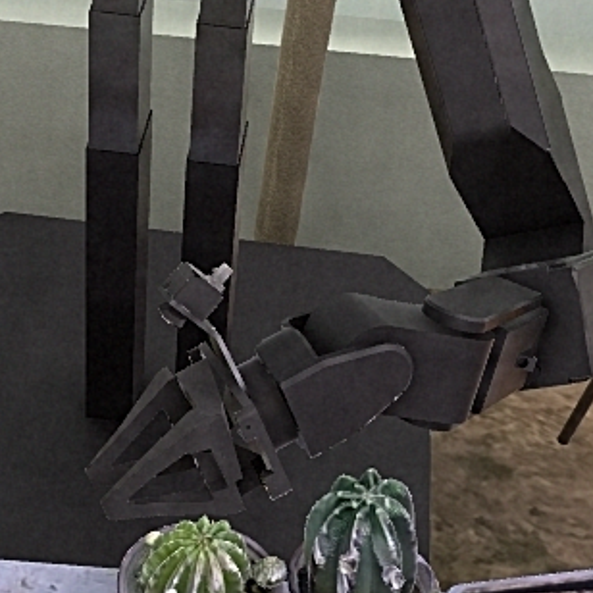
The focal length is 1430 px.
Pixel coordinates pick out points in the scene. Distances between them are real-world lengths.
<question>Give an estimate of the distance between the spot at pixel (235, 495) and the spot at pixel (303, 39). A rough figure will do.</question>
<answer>about 3ft</answer>
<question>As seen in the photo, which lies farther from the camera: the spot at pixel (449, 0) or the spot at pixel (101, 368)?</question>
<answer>the spot at pixel (101, 368)</answer>
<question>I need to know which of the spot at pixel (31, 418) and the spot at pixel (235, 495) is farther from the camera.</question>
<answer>the spot at pixel (31, 418)</answer>
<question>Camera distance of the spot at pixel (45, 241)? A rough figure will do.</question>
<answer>about 6ft</answer>
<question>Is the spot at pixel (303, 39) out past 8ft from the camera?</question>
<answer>nope</answer>
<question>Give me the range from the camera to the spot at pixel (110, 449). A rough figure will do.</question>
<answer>about 3ft</answer>
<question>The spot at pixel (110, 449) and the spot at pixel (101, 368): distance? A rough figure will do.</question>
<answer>about 2ft</answer>
